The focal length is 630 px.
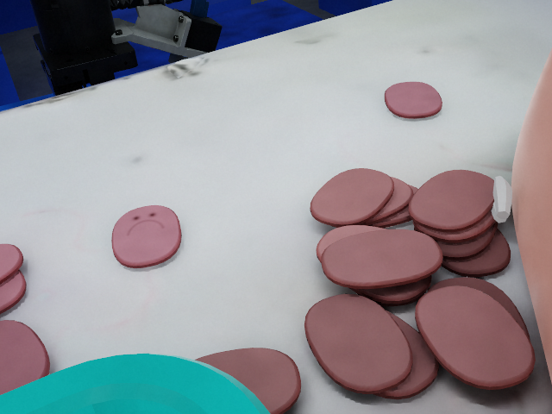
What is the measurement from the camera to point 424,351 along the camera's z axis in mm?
165

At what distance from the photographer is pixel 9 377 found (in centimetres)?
16.8

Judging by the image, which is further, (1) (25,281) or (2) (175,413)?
(1) (25,281)

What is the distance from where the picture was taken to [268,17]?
5.454 ft

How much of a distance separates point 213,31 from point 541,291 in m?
0.415

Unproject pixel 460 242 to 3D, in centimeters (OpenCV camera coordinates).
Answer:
(5.6, 1.1, 19.5)

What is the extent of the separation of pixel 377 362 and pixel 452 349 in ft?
0.061

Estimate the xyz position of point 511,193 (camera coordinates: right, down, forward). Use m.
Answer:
(0.074, -0.004, 0.200)

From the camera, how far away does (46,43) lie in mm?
477

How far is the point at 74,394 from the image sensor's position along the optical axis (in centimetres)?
11.1

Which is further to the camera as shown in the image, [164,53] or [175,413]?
[164,53]

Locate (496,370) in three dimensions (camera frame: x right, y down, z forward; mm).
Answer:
(52, 39, 151)

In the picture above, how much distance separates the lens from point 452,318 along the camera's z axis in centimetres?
16.6

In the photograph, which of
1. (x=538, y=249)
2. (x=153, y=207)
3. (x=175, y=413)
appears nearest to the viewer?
(x=175, y=413)

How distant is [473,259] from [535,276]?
22mm

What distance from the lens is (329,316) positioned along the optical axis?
0.174 m

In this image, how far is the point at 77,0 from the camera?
0.455 m

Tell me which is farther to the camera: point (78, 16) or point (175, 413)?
point (78, 16)

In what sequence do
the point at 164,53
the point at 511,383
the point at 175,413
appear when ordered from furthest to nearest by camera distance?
the point at 164,53 > the point at 511,383 > the point at 175,413

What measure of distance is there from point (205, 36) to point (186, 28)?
0.020 m

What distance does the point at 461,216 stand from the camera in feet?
0.648

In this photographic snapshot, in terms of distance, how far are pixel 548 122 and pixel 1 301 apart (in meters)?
0.177

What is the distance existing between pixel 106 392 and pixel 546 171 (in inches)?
5.37
